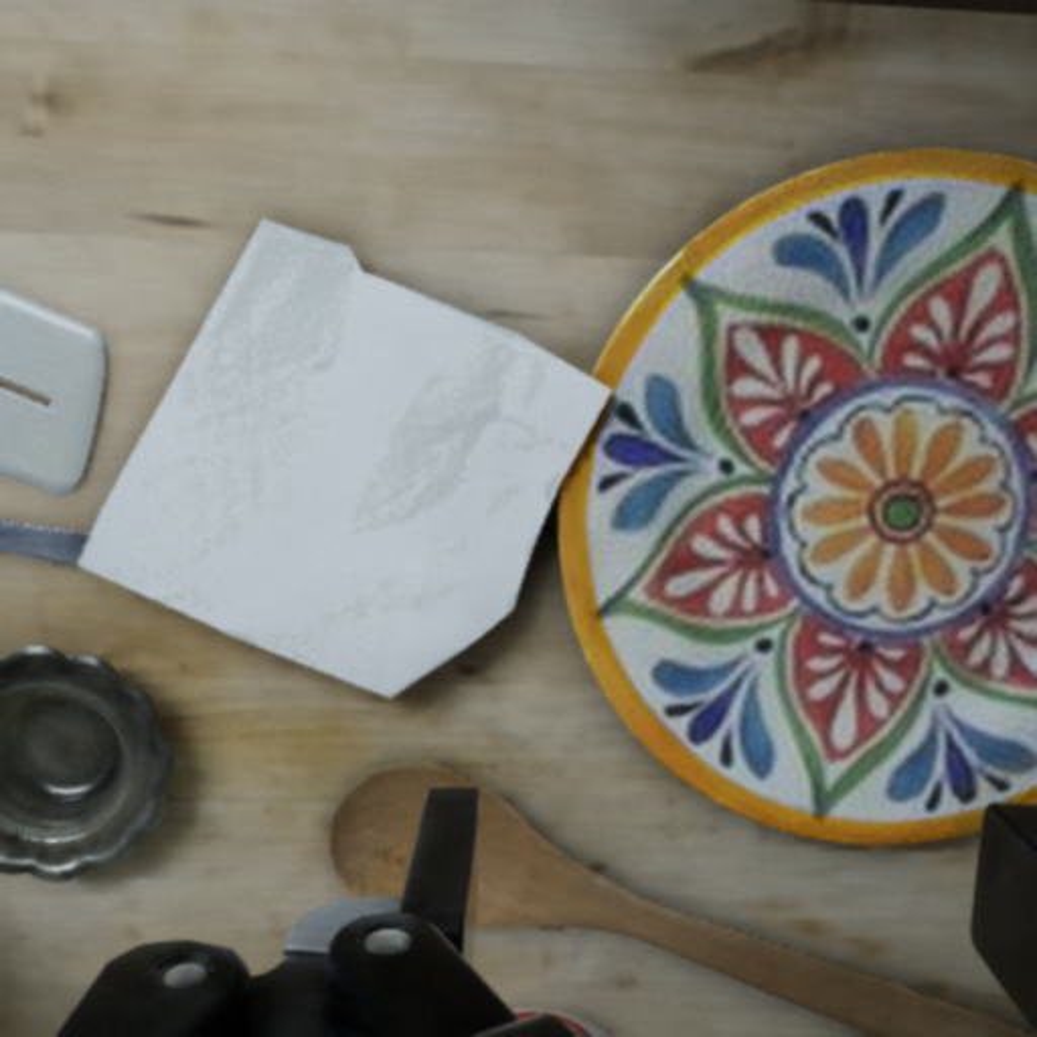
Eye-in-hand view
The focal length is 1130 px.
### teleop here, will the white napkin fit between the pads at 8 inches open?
Yes.

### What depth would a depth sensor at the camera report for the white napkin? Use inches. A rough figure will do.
16 inches.

